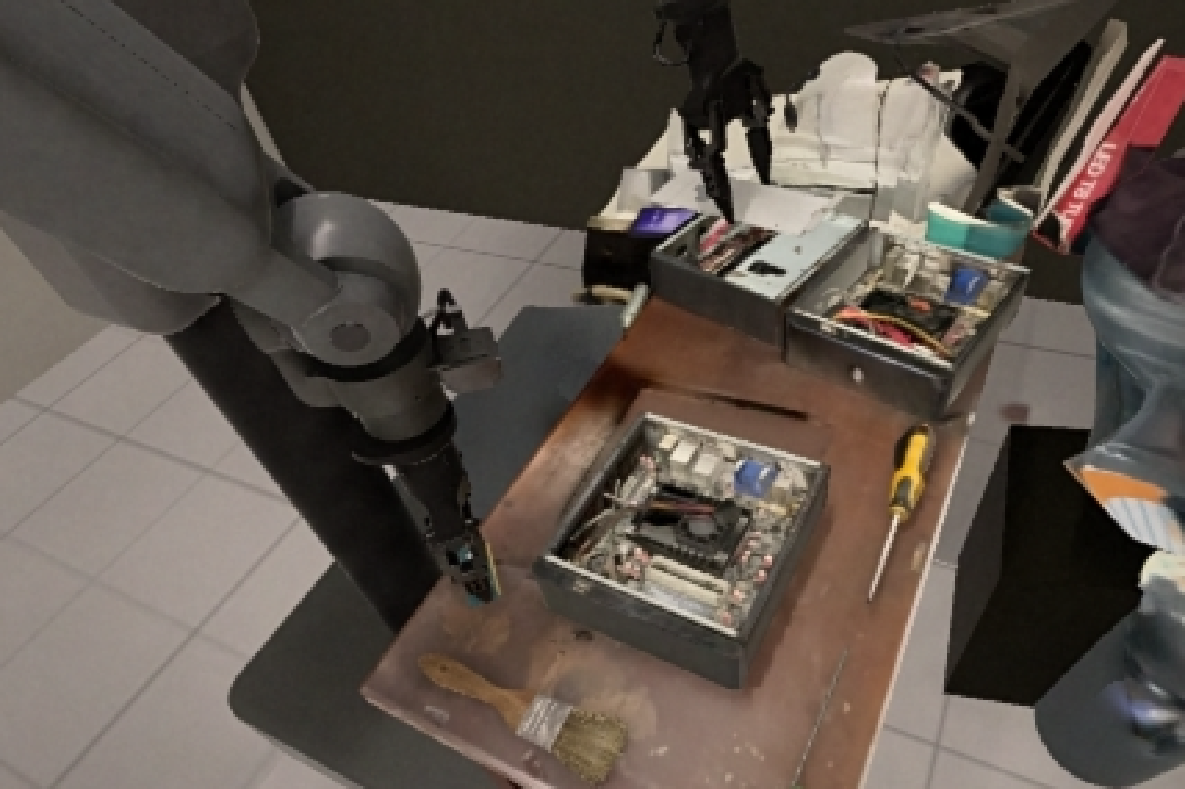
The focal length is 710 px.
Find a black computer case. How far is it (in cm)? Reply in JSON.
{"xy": [732, 582], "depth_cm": 63.4}
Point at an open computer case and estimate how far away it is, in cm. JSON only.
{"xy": [682, 269], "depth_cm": 88.0}
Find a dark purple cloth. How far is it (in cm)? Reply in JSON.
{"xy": [1131, 217], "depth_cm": 79.0}
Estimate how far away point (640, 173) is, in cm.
120.5
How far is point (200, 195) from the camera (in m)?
0.315
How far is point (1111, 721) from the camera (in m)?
1.102
